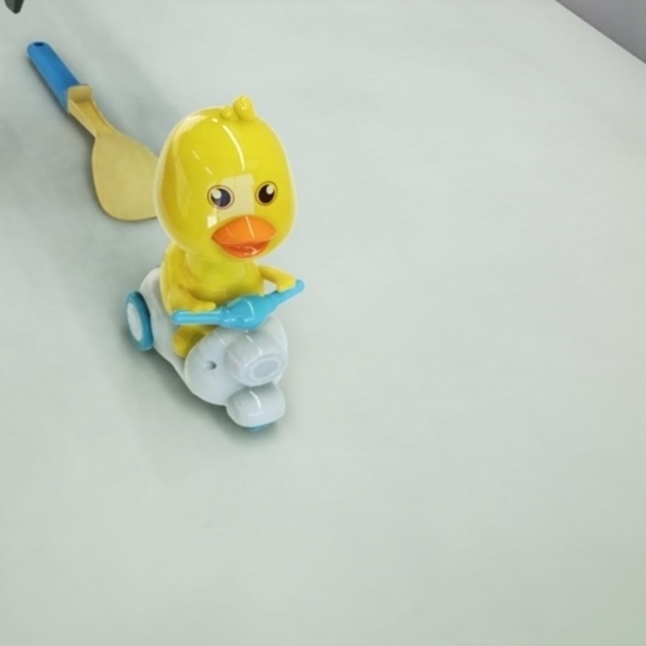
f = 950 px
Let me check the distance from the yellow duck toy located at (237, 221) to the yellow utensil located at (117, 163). 175 mm
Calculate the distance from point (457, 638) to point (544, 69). 457 mm
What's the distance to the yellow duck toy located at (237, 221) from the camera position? 327 mm
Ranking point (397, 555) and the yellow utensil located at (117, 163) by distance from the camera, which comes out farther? the yellow utensil located at (117, 163)
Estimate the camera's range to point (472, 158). 561 mm
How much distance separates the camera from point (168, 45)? 608 mm
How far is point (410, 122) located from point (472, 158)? 49 mm
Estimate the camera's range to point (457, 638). 326 mm
